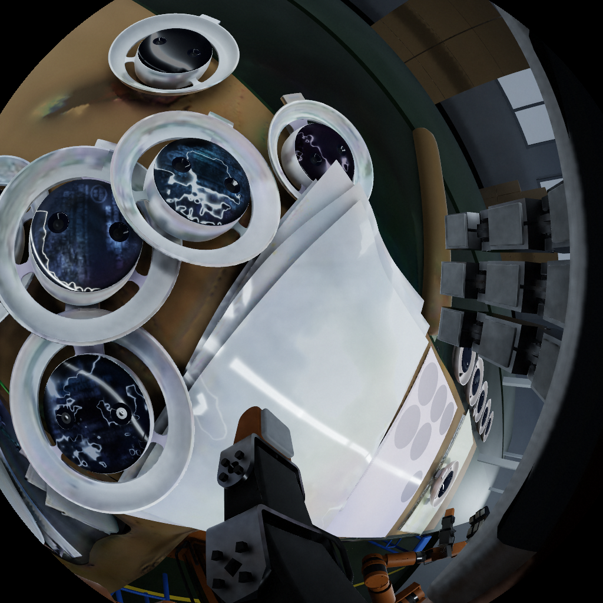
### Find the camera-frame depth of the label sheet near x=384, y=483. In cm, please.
Depth: 33.0 cm.

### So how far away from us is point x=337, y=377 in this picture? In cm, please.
25.8 cm, roughly.

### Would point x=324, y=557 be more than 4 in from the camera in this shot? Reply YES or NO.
NO

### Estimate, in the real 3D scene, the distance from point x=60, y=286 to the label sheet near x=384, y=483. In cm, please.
Looks like 49.6 cm.

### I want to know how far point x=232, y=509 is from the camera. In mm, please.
Approximately 63 mm.

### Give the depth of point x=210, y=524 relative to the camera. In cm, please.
Depth: 16.2 cm.

